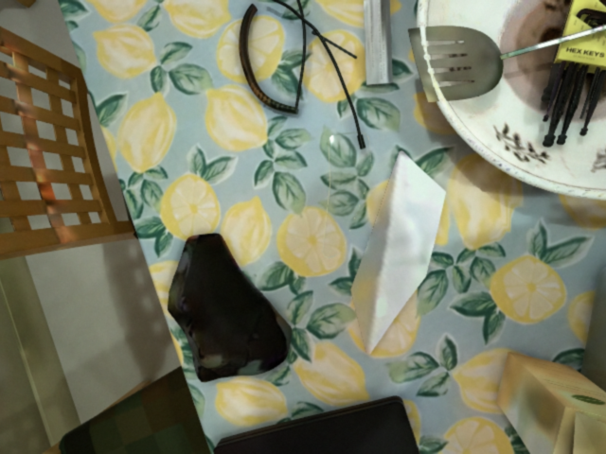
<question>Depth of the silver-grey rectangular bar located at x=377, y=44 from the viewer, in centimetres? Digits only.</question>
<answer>44.2</answer>
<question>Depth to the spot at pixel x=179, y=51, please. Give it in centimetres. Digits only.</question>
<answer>47.9</answer>
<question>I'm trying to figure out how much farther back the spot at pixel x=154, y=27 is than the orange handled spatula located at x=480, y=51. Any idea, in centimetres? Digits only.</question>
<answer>10.0</answer>
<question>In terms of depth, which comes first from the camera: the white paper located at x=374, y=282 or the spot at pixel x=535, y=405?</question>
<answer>spot at pixel x=535, y=405</answer>
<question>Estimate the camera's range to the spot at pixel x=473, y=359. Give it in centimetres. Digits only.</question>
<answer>43.8</answer>
